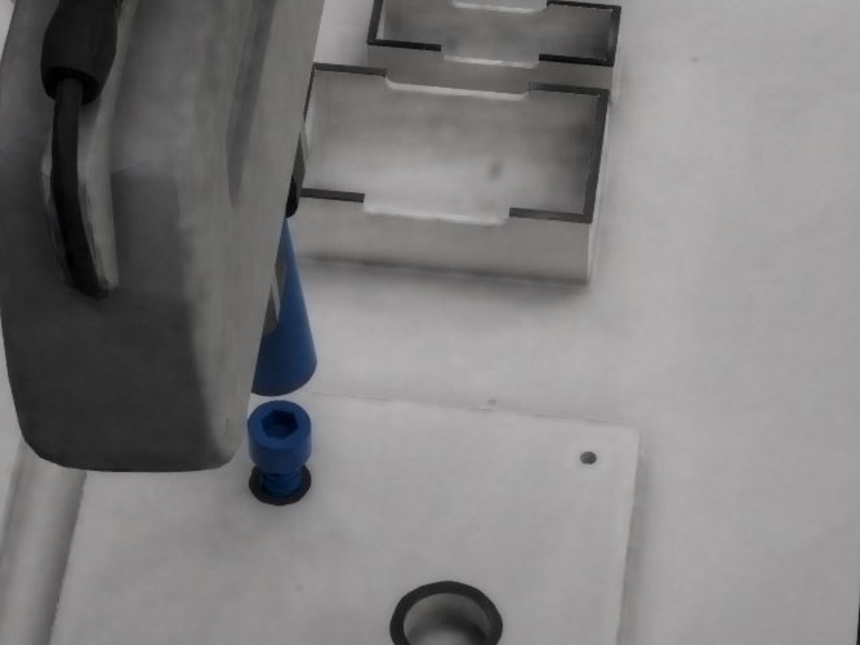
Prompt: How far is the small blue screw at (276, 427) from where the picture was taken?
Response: Around 907 mm

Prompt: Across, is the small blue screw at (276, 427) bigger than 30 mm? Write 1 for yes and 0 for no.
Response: 0

